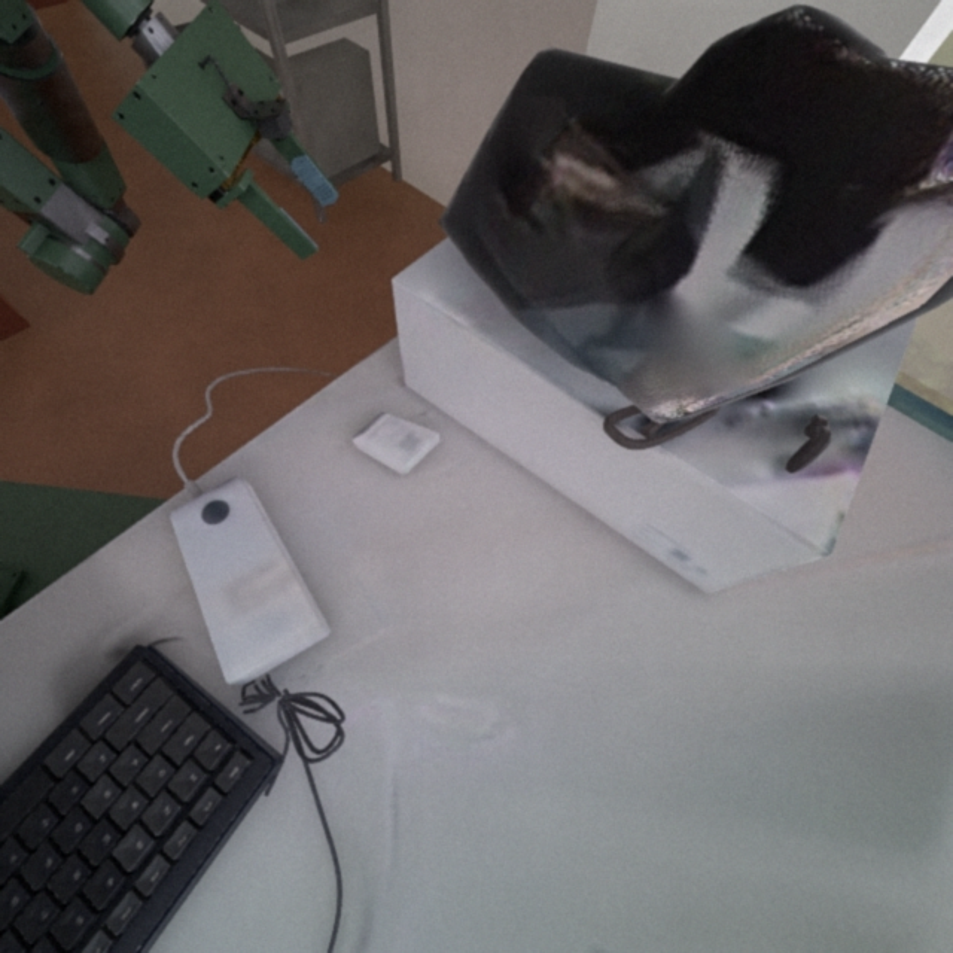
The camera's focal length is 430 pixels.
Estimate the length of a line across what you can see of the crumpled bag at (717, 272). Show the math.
Real size ≈ 14.0 cm
Edges: (683, 74), (739, 398)
Size in the image = √((739 - 683)² + (398 - 74)²) = 329 px
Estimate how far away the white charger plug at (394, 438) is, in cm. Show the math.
Real size ≈ 5.9 cm
Edges: (368, 423), (424, 456)
Size in the image = √((424 - 368)² + (456 - 423)²) = 65 px
Distance from the camera = focal length · real size / size in the image = 430 · 5.9 / 65 = 39.0 cm
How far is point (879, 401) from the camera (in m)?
0.307
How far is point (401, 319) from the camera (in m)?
0.356
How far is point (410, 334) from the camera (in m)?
0.364
